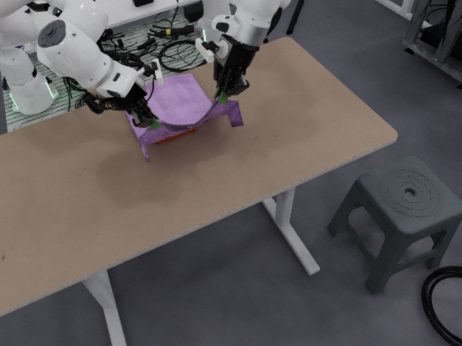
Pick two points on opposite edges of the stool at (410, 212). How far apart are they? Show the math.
Real size ~ 44.1 cm
Edge pixels: (357, 248), (448, 187)
Size in pixels = sqrt((448 - 357)**2 + (248 - 187)**2) = 110 px
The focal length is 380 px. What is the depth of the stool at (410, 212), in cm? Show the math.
Distance from the camera = focal length * real size / size in pixels = 380 * 44.1 / 110 = 152.3 cm
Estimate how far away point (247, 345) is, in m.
1.58
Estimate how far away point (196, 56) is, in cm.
168.9
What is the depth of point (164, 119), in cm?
123.1
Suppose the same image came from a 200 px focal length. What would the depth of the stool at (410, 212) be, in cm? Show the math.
Distance from the camera = focal length * real size / size in pixels = 200 * 44.1 / 110 = 80.2 cm
